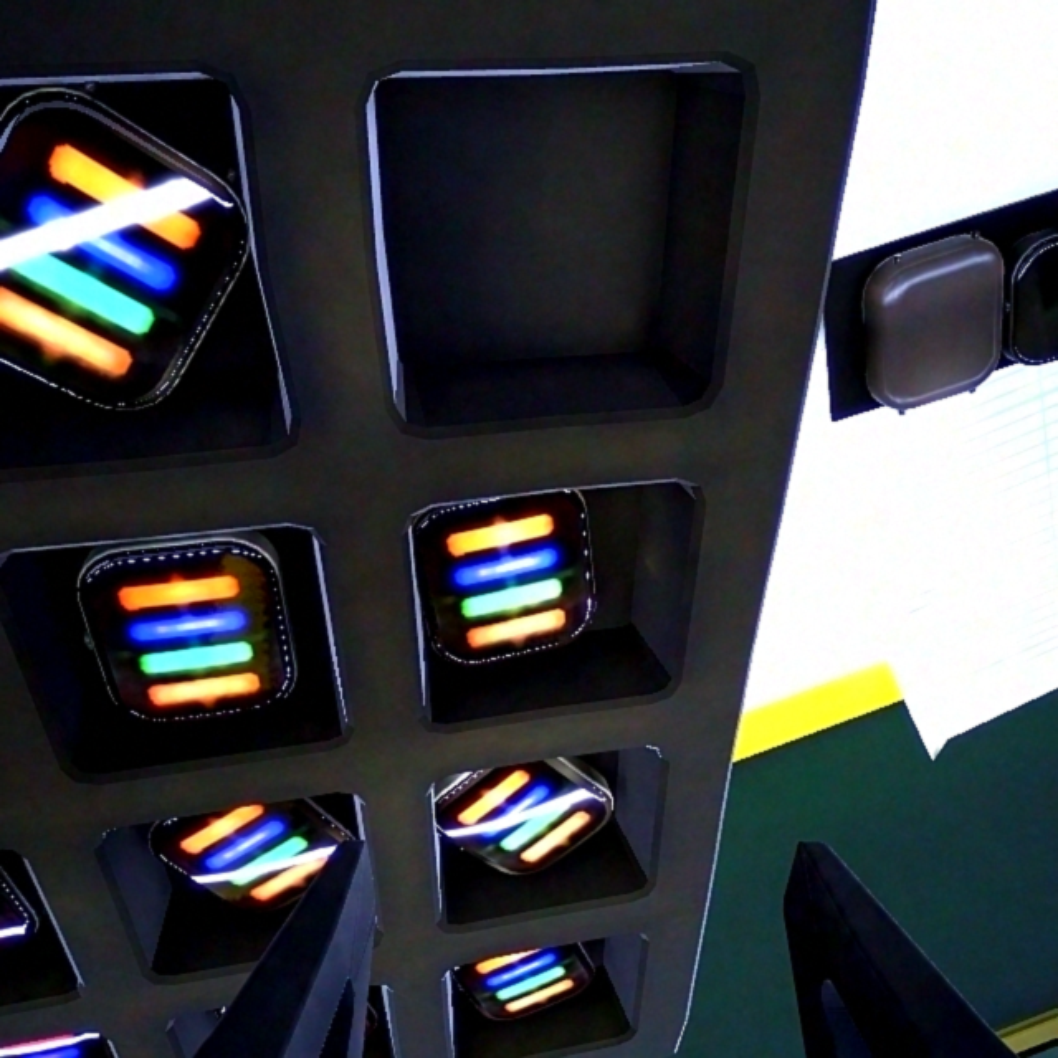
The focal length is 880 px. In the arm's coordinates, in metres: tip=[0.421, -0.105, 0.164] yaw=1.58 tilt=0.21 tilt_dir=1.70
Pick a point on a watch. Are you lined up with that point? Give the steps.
Watch: at (207, 640)
Spot straight below the gripper: (470, 508)
Gap right in the image ≈ -0.059 m
Gap up in the image ≈ -0.026 m
Image right, in the arm's axes = (cos(yaw), sin(yaw)) = (cos(1.58), sin(1.58)) = (-0.009, 1.000)
Image up, in the arm's axes = (-sin(yaw), cos(yaw)) = (-1.000, -0.009)
Move = gap right × image right + gap up × image up = -0.059 × (-0.009, 1.000) + (-0.026) × (-1.000, -0.009) = (0.027, -0.059) m
New position = tip + move = (0.421, -0.105) + (0.027, -0.059) = (0.448, -0.164) m
Length of the move = √(0.027² + (-0.059)²) = 0.065 m
Lined up (within 0.02 m)? 0.065 ≥ 0.02, so no
